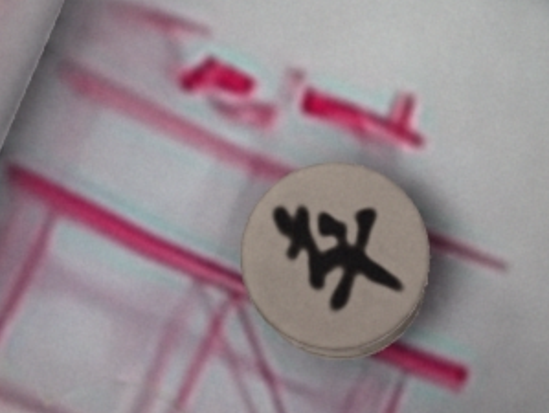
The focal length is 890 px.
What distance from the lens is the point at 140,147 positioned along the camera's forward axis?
0.486 ft

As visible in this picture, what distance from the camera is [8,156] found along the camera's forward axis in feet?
0.489

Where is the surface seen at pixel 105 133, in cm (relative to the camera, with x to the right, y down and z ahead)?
(-2.7, -1.2, 14.9)

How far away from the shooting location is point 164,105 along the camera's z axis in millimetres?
149

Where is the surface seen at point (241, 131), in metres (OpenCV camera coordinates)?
(-0.005, -0.012, 0.148)

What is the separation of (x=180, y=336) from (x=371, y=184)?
0.136ft

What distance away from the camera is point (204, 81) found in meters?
0.150

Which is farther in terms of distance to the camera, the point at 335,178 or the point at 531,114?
the point at 531,114

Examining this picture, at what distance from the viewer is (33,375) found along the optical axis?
0.142 metres

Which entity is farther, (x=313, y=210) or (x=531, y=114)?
(x=531, y=114)

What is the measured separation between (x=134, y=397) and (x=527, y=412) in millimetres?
62

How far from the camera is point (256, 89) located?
0.149m

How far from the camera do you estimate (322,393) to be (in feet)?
0.454

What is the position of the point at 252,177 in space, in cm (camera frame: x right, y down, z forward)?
(-0.4, -0.5, 14.6)

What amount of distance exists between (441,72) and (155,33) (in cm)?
4.8

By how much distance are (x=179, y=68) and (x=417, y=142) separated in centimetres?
4.1

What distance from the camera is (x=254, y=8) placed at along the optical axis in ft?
0.495

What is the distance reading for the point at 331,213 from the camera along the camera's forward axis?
0.402 ft

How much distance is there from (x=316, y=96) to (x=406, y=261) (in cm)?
3.9
